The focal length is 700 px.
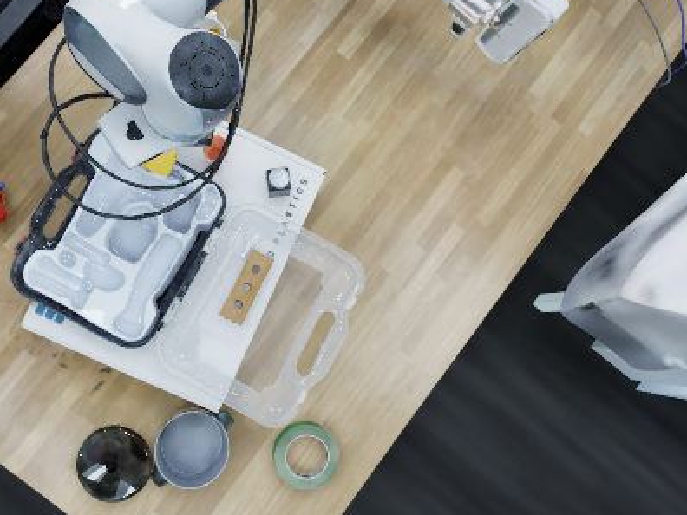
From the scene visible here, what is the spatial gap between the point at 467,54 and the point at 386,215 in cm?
34.2

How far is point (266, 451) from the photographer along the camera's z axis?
1173 millimetres

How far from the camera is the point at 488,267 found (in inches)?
50.29

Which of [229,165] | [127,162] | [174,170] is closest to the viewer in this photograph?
[127,162]

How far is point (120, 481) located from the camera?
1111 mm

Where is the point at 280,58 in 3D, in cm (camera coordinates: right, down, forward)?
(-11.4, -35.5, 124.6)

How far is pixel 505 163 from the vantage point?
4.276 ft

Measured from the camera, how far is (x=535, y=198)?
1.307 meters

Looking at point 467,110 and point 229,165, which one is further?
point 467,110

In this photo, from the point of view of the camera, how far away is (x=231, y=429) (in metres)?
1.166

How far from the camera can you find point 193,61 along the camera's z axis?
2.036 ft

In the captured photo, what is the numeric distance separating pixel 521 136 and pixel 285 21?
0.479 metres

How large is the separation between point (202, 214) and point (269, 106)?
29.5 cm

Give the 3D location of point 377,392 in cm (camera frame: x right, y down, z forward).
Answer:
(5.9, 23.8, 121.8)

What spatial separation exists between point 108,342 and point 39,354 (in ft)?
0.566

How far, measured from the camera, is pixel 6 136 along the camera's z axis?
1147 millimetres

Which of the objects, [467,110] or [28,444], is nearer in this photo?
[28,444]
